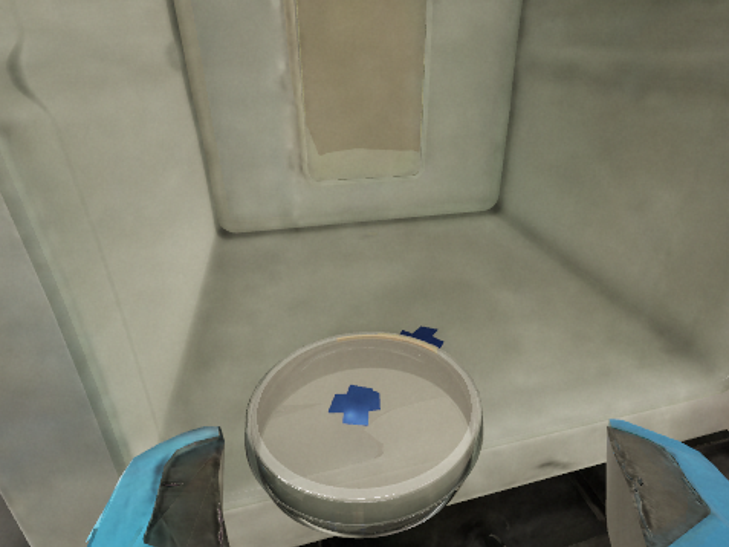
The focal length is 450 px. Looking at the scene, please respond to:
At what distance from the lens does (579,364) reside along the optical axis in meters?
0.23

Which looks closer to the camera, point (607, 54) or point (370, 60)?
point (607, 54)

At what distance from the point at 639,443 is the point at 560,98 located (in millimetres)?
289

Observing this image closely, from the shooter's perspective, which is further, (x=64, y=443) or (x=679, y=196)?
(x=679, y=196)

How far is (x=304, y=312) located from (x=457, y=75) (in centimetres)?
24.2

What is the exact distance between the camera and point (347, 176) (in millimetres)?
393

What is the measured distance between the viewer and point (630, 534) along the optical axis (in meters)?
0.08

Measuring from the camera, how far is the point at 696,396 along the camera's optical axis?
0.673 ft

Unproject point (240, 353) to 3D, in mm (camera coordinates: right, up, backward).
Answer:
(-64, -42, -245)

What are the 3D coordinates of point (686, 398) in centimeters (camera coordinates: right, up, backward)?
(15.9, -6.1, -20.4)

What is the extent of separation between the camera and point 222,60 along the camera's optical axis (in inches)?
13.26

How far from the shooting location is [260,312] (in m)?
0.28

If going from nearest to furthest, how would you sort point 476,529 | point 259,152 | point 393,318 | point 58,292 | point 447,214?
1. point 58,292
2. point 476,529
3. point 393,318
4. point 259,152
5. point 447,214

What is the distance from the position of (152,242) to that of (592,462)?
0.748 ft

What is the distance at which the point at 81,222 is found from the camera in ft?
0.46

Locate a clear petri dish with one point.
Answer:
(356, 445)

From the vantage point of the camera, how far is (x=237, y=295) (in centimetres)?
30.1

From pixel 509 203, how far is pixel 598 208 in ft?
0.41
